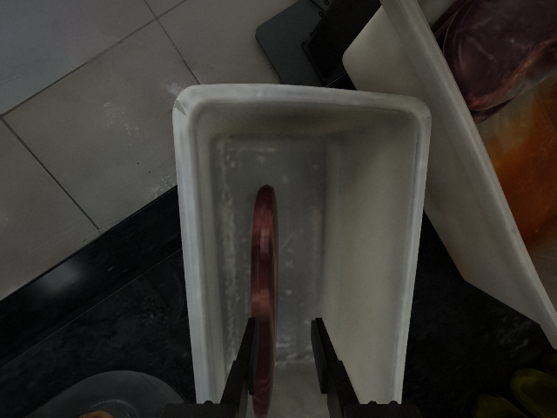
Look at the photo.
Compute the norm of the vector from point column 381, row 339 to the steak located at column 265, row 231. Measure in cm. Roughly is fine.
=> 15cm
Tell me the distance from the viewpoint to the steak located at column 265, row 231. Measure in cm. Roughly is fine.
=> 20cm
is the camera less than 60cm away from point column 175, row 178
=> nope
